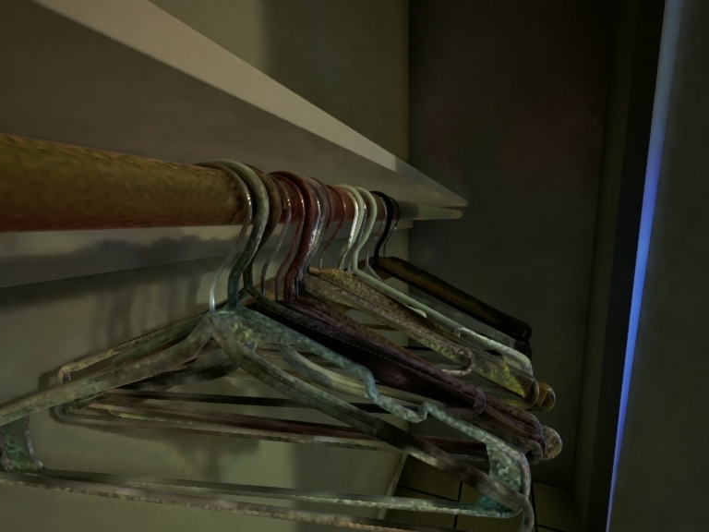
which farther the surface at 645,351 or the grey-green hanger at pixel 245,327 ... The surface at 645,351
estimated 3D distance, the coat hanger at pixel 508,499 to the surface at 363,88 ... 98.8 cm
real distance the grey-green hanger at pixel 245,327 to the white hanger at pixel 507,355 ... 25.0 cm
